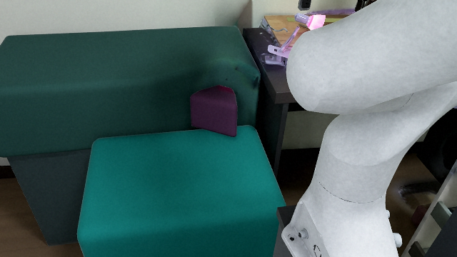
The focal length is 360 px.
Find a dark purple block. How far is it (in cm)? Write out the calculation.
Pixel: (219, 106)
Endpoints: (213, 86), (213, 132)
Apparent span = 132 - 86 = 46 px
Real span ≈ 15.5 cm
Depth = focal length × real span / apparent span = 360 × 15.5 / 46 = 121.3 cm
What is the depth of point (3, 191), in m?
1.71
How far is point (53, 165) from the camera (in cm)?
123.8
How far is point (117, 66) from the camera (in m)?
1.14
